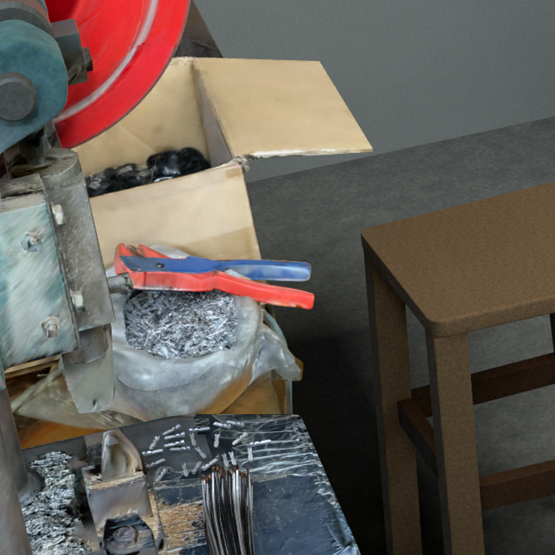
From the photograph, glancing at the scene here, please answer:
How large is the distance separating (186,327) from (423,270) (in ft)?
2.75

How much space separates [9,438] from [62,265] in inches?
9.73

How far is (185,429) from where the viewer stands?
1.64 meters

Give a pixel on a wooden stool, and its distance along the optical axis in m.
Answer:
[462,290], 2.522 m

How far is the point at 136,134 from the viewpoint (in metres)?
2.15

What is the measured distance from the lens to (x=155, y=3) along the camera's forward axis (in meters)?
1.52

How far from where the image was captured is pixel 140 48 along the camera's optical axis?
60.03 inches

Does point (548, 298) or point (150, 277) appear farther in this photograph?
point (548, 298)

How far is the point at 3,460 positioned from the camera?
1382mm

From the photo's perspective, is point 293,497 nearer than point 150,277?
Yes

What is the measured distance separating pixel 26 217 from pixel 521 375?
1.61m

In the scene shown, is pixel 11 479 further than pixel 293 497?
No

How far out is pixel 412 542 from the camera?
9.593ft

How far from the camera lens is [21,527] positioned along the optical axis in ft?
4.62

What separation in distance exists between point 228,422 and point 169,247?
0.29 m

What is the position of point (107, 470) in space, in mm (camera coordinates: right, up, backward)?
(-126, -144, -1505)

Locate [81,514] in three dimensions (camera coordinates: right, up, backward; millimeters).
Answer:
(-151, -182, -1555)

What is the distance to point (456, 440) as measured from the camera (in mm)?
2540
